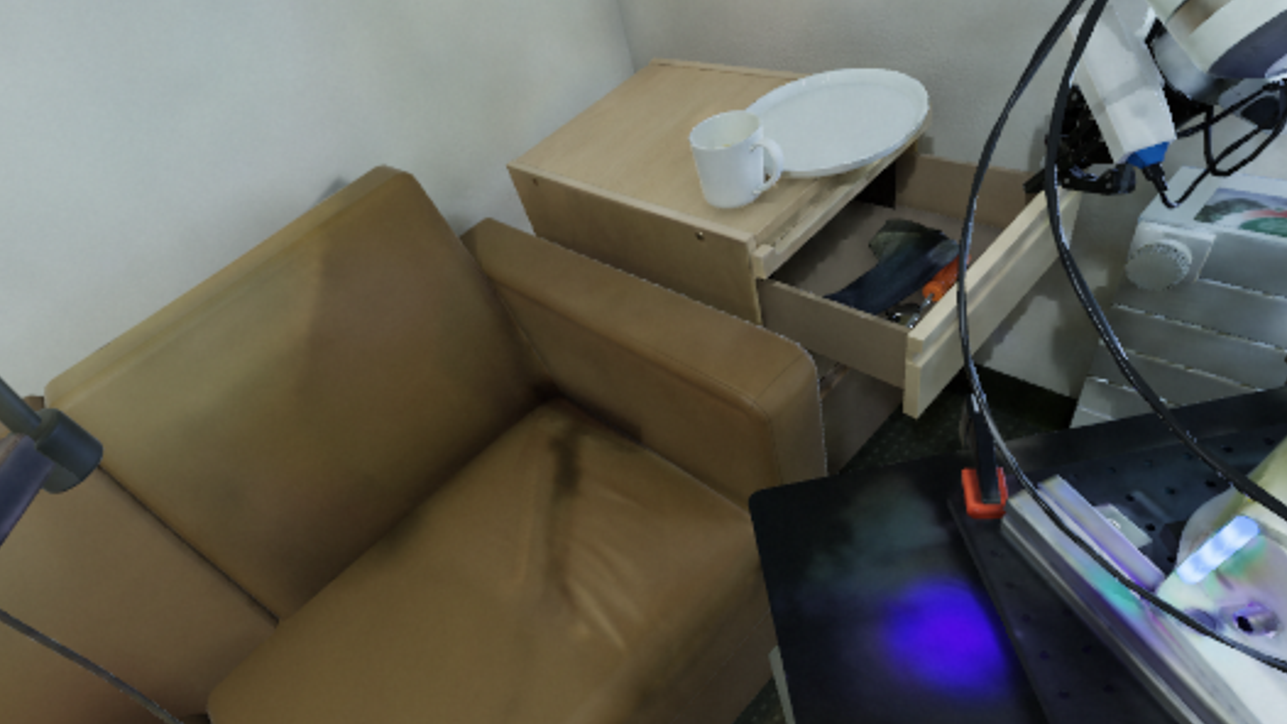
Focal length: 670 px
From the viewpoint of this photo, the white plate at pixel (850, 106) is 0.971 meters away.
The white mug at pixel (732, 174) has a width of 0.105 meters.
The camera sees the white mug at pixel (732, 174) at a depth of 0.853 meters.
